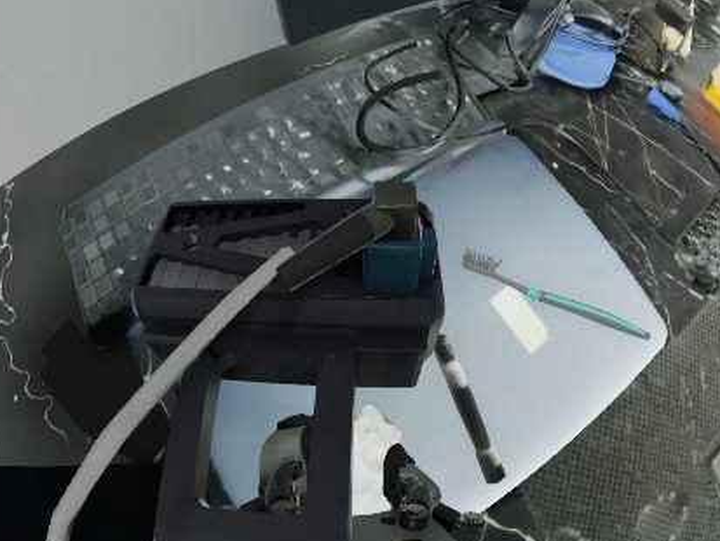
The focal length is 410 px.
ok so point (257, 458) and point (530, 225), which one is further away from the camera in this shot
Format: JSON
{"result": "point (530, 225)"}
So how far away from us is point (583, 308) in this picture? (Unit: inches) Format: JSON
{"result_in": 11.2}
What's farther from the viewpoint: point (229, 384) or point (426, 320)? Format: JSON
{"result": "point (229, 384)"}
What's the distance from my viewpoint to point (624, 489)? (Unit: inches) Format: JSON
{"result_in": 10.2}
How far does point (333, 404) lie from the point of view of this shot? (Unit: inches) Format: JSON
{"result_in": 2.6}
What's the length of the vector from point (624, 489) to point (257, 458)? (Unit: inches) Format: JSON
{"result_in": 12.0}
